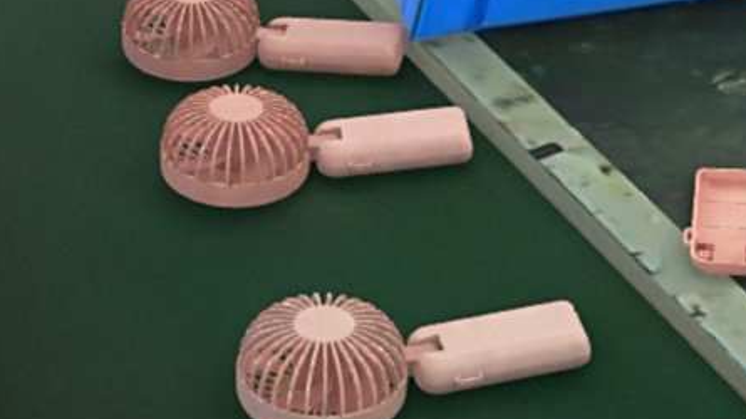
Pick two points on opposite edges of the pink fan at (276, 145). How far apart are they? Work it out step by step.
True span ≈ 18.6 cm
Edge pixels: (161, 145), (472, 145)
Span in the image = 472 - 161 = 311 px
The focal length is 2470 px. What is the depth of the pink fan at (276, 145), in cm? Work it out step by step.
Depth = focal length × true span / span in the image = 2470 × 18.6 / 311 = 147.7 cm
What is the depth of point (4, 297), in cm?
140.6
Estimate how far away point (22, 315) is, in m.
1.39
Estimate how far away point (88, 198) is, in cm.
149.0
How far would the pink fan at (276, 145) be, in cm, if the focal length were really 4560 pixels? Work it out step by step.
Depth = focal length × true span / span in the image = 4560 × 18.6 / 311 = 272.7 cm
